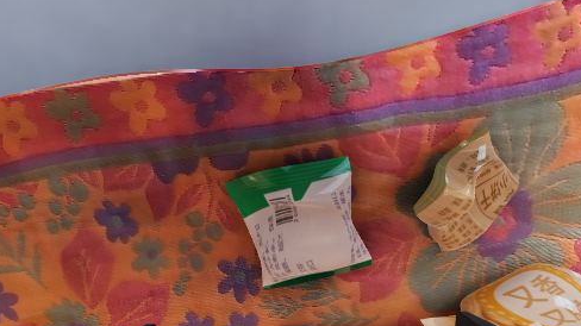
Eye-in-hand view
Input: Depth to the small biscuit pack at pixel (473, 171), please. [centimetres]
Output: 17.8cm
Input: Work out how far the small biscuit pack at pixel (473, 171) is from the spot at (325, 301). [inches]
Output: 4.9in
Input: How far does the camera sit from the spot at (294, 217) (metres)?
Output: 0.194m
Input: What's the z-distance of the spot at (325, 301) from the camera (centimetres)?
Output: 23.3cm
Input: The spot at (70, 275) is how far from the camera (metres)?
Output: 0.229m
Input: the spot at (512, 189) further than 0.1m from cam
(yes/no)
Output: Yes
